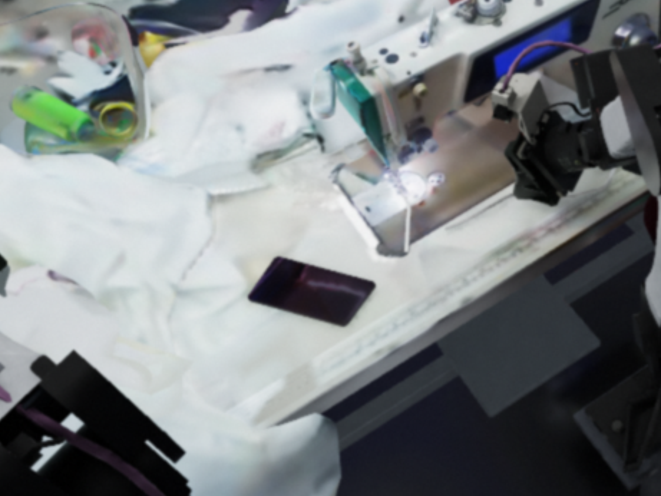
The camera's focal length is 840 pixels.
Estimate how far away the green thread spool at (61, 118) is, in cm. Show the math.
Physical size ≈ 13.3 cm
Endpoints: (11, 93), (92, 134)
Size in the image = √((92 − 11)² + (134 − 93)²) = 91 px
Distance = focal length × physical size ÷ size in the image = 840 × 13.3 ÷ 91 = 122.8 cm
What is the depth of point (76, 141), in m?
1.21
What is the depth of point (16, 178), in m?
1.10
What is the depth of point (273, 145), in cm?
120.0
